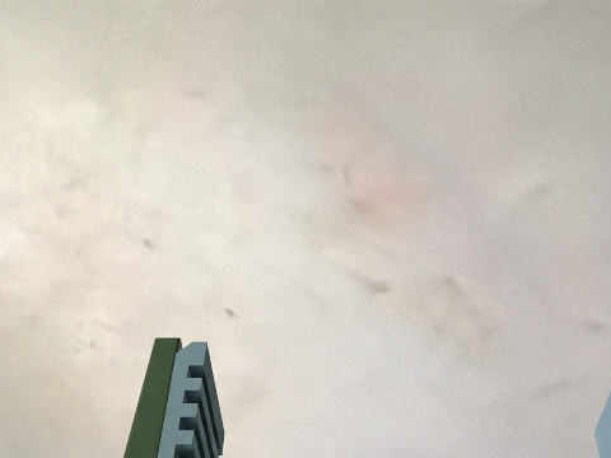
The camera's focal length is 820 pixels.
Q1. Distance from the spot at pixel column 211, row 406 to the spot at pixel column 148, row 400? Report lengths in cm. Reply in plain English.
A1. Somewhere around 1.3 cm.

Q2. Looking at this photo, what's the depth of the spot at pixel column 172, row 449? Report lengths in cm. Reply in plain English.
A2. It's about 10.3 cm away.

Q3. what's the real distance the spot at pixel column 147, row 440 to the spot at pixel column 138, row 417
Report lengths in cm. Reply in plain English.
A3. That's roughly 0.4 cm.

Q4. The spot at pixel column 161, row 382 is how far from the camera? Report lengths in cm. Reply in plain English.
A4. Approximately 11.0 cm.

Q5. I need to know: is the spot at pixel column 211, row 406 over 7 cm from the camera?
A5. yes

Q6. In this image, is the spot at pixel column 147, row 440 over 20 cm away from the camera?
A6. no

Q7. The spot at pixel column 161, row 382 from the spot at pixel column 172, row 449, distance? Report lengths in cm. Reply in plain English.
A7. The distance is about 1.0 cm.

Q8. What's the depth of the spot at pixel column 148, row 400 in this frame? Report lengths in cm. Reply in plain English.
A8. 10.8 cm.

